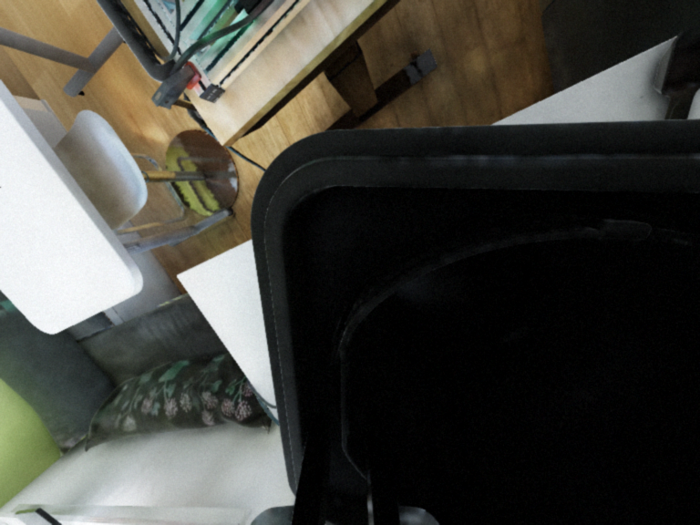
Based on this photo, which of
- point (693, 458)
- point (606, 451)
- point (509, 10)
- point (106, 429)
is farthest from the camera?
point (106, 429)

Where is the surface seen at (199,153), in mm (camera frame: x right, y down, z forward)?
(-880, -636, 1367)

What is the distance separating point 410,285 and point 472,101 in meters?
1.24

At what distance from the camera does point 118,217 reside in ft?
3.17

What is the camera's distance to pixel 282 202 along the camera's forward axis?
0.06 m

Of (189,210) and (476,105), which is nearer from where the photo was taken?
(476,105)

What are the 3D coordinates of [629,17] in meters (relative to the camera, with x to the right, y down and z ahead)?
(0.675, -0.591, 0.566)

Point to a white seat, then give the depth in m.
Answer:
(94,139), 0.853 m

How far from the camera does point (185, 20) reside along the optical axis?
0.42 meters

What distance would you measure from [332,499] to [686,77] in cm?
52.4

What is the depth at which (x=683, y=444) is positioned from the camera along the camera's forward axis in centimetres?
8.6

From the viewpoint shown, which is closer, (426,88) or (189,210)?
(426,88)

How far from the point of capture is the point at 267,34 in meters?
0.42

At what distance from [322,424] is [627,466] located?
12.8 centimetres

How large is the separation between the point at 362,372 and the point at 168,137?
184.1 centimetres

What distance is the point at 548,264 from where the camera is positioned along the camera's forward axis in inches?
5.77

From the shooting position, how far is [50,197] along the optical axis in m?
0.75

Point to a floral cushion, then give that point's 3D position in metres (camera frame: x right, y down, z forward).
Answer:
(163, 396), at (-0.843, 0.608, 1.059)

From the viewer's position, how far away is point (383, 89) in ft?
3.26
